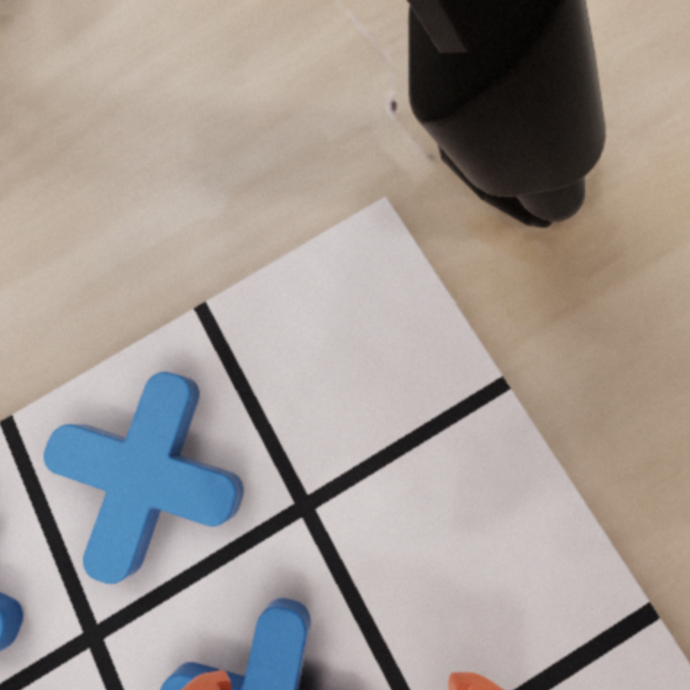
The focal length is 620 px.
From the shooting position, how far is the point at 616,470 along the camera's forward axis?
156 mm

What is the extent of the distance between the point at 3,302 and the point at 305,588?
0.114 meters

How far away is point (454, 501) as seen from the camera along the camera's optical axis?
0.157 metres

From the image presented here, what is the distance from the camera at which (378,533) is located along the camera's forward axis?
6.21 inches

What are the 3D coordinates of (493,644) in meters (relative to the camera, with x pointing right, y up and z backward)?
(0.034, -0.067, -0.152)

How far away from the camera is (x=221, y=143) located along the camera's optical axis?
0.177 metres

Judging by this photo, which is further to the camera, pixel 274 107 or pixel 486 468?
pixel 274 107

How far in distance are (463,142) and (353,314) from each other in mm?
75

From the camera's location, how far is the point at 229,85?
179 millimetres

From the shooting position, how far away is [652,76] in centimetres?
16.7

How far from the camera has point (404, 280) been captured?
0.539 ft

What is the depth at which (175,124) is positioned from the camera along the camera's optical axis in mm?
179

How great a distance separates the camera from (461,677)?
0.116 meters

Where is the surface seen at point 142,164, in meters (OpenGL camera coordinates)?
(-0.060, 0.054, -0.179)

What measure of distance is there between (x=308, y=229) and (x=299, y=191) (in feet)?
0.039

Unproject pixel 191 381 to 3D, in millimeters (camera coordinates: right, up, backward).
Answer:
(-39, -9, -163)

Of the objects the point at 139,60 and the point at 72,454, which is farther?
the point at 139,60

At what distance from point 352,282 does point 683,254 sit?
88mm

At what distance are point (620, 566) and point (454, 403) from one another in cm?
5.2

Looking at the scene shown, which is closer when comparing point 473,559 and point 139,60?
point 473,559

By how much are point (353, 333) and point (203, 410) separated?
0.044 m
